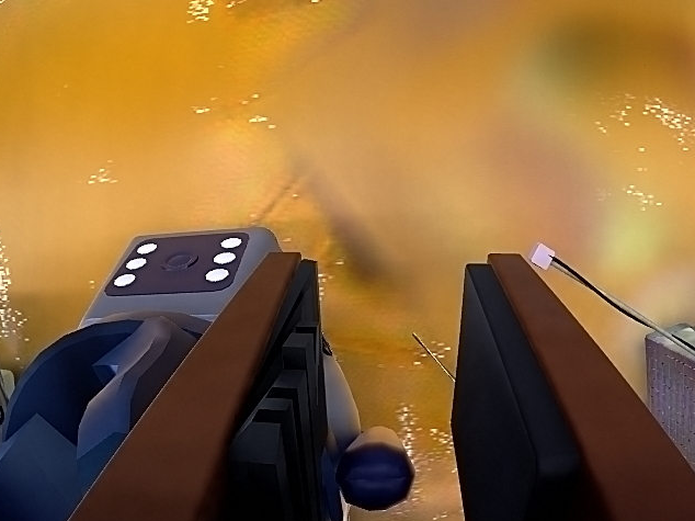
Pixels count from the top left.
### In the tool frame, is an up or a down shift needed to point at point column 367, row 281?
Down.

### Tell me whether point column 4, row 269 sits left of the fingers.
Yes.

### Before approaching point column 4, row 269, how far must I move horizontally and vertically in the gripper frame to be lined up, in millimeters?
Left by 204 mm, down by 54 mm.

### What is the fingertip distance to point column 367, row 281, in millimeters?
Approx. 173 mm.

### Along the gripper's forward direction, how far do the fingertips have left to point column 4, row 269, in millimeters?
Approx. 154 mm.

